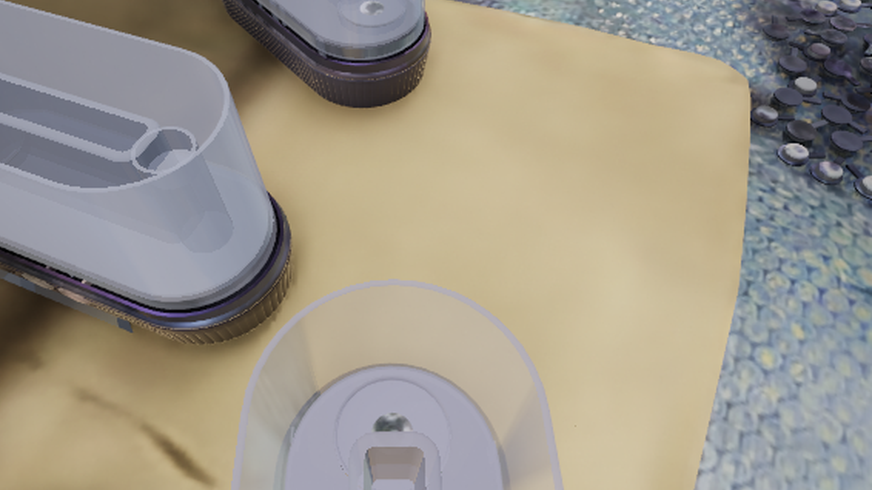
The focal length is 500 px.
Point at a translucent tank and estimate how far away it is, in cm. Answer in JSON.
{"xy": [108, 119], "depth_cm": 17.3}
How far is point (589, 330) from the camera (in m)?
0.22
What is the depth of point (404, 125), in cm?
28.2
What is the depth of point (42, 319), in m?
0.23
